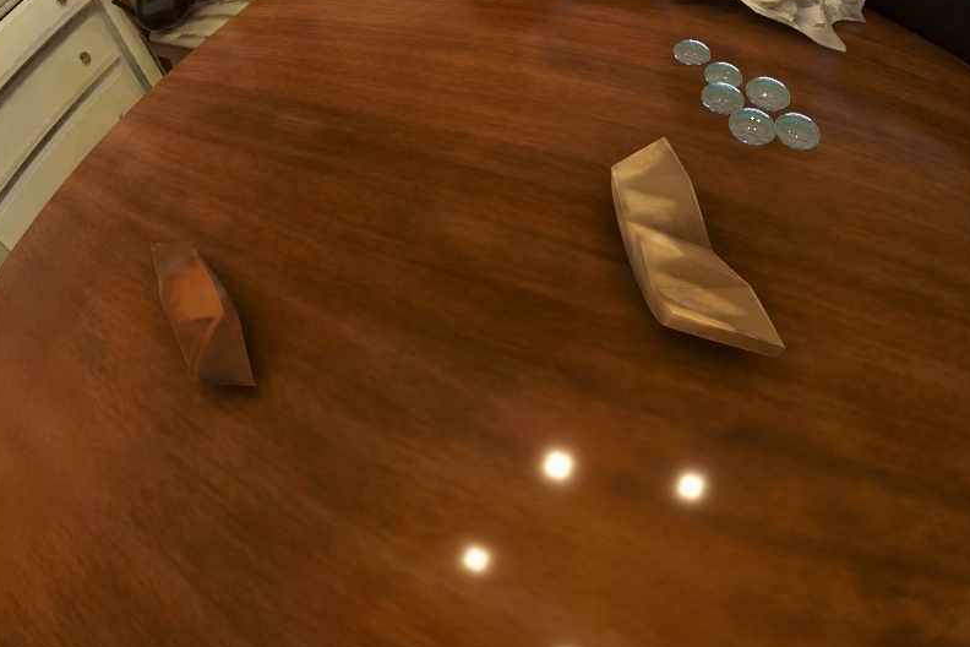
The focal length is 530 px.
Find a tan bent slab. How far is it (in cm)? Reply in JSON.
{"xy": [668, 235], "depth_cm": 16.4}
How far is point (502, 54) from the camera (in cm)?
25.0
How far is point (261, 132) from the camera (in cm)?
23.0
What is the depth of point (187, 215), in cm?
20.3
